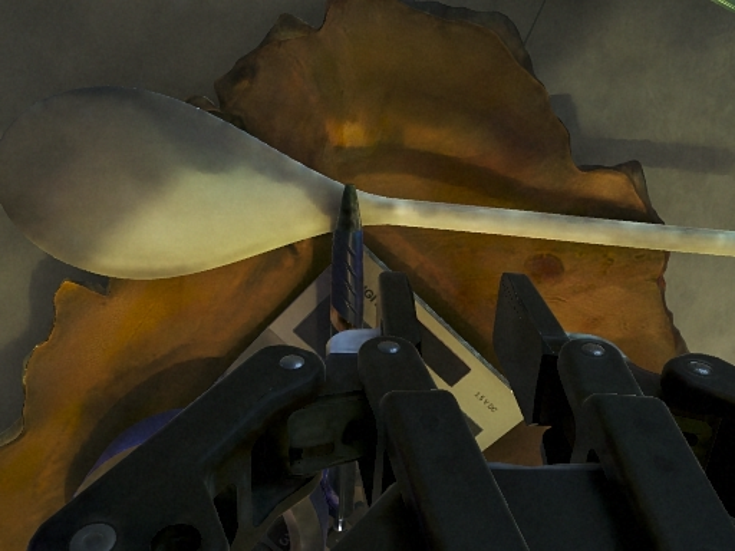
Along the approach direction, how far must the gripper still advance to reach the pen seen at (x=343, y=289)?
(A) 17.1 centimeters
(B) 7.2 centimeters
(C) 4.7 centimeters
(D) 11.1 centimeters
(C)
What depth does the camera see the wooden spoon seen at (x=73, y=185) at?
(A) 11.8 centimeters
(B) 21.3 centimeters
(B)
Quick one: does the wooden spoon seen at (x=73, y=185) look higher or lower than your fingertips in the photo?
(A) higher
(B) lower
(A)
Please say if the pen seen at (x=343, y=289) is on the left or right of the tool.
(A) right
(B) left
(B)
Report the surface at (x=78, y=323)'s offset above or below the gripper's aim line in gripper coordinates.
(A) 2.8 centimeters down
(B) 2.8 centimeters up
(A)
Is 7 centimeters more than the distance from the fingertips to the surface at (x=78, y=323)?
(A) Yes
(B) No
(B)
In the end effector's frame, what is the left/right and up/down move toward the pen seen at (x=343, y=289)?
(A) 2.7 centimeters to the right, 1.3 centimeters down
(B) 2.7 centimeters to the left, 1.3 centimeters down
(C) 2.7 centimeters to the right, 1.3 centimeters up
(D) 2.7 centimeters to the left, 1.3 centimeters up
(B)
